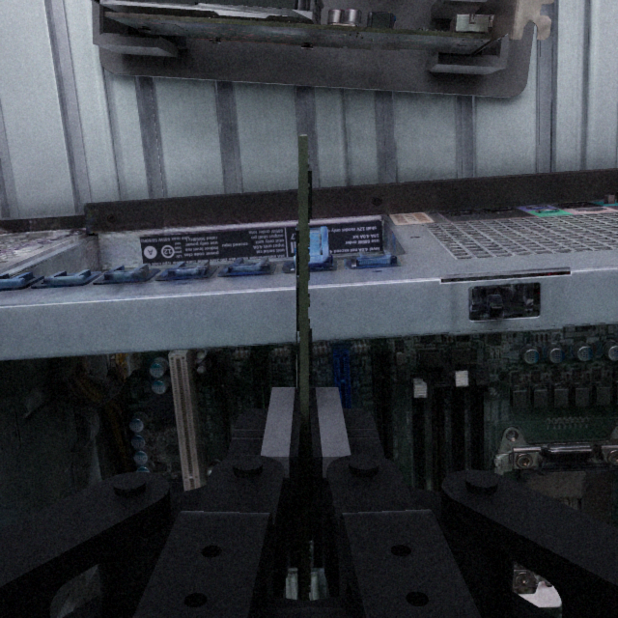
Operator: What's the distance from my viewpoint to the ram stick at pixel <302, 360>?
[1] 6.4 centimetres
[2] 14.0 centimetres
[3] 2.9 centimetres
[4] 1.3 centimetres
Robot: [2]
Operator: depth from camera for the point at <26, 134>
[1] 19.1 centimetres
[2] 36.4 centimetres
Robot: [2]
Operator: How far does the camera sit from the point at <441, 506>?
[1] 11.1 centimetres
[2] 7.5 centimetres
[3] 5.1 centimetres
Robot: [1]
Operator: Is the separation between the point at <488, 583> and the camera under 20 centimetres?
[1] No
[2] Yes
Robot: [2]
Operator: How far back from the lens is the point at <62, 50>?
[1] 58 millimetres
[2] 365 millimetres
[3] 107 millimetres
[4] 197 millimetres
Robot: [2]
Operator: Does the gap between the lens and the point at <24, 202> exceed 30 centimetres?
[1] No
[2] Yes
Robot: [2]
